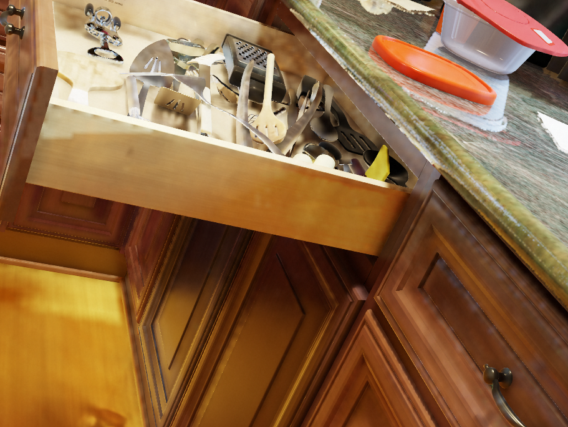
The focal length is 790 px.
measured depth of the spot at (32, 133) - 2 feet
spatial distance the spot at (32, 133) to the spot at (122, 379) - 4 feet
distant one of the spot at (183, 273), the spot at (122, 379) - The spot at (122, 379)
the spot at (394, 103)/the spot at (164, 249) closer to camera - The spot at (394, 103)
the spot at (83, 265) depth estimate - 6 feet
the spot at (186, 238) z distance from camera - 5 feet
